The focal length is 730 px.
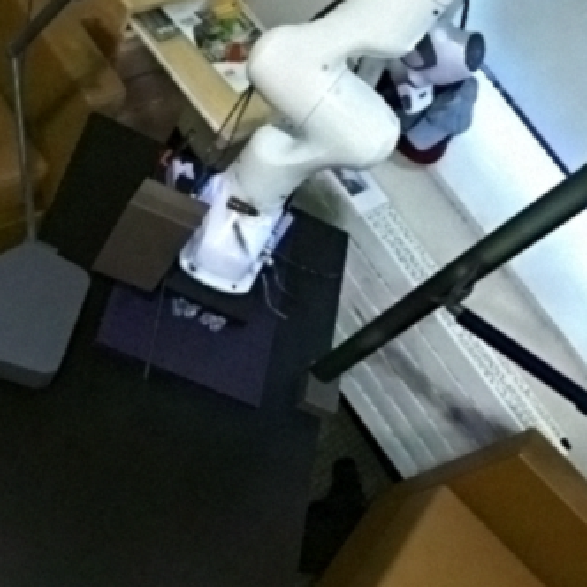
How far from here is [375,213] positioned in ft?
6.326

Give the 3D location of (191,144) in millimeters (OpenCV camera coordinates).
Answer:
(-337, -485, 2424)

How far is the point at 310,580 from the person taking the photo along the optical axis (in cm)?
202.0

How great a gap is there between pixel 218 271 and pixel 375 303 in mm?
759

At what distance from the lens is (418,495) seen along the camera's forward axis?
6.120ft

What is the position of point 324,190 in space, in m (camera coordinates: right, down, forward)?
(0.072, -0.261, 1.940)

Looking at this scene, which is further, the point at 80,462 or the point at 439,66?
the point at 439,66

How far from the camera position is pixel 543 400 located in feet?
6.188

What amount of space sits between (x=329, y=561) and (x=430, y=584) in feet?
1.340

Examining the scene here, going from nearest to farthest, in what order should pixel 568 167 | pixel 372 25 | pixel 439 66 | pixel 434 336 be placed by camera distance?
1. pixel 372 25
2. pixel 439 66
3. pixel 434 336
4. pixel 568 167

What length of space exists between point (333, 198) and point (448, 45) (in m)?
0.567

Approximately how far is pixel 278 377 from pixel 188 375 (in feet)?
0.632

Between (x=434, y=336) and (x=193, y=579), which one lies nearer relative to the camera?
(x=193, y=579)

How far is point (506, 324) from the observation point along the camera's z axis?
188.0 cm

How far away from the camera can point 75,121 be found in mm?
1587

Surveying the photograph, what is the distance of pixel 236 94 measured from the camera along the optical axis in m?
1.746

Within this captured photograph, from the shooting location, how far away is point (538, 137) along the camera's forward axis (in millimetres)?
2027
